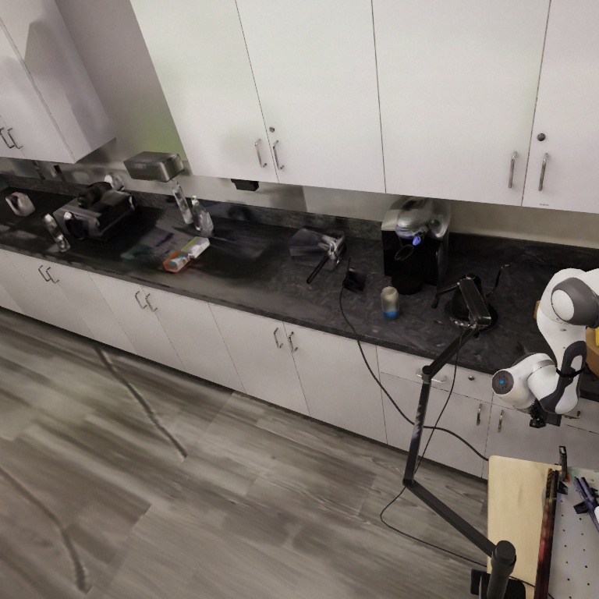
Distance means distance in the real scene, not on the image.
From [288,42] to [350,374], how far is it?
130.6 cm

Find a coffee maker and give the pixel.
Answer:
(411, 242)

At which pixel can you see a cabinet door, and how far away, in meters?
(140, 306), 2.538 meters

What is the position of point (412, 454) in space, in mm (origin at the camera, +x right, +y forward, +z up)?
(269, 1114, -366)

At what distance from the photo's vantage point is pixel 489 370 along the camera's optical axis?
1617mm

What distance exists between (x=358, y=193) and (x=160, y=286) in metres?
1.068

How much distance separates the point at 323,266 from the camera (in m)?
2.160

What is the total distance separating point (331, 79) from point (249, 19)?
0.324m

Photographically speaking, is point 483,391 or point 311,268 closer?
point 483,391

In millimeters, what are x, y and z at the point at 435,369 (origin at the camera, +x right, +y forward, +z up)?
(362, 1251, -186)

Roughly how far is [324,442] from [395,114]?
1677 mm

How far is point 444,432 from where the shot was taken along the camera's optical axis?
79.17 inches

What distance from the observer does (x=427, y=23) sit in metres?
1.278

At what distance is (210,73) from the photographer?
1.724 m

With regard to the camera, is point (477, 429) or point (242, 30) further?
point (477, 429)

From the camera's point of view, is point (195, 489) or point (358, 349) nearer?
point (358, 349)

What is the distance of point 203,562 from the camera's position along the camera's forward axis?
2.142 meters

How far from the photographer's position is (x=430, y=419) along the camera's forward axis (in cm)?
199.3

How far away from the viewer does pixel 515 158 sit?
1.402 meters
